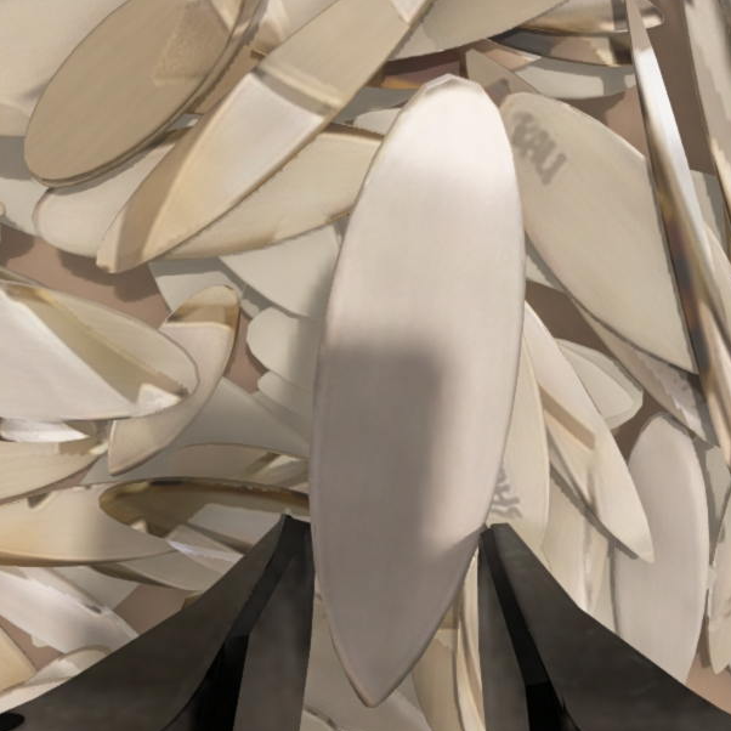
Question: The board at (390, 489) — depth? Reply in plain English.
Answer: Relative to the camera, the board at (390, 489) sits at a depth of 6 inches.

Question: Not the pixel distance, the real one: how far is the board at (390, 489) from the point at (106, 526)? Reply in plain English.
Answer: Going straight from the board at (390, 489) to the point at (106, 526) covers 6 inches.

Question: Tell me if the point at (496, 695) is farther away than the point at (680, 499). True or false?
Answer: false

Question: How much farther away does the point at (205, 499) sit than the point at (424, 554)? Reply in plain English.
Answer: The distance from the camera to the point at (205, 499) exceeds that to the point at (424, 554) by 4 inches.

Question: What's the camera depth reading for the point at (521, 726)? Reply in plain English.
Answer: The point at (521, 726) sits 4 inches from the camera.

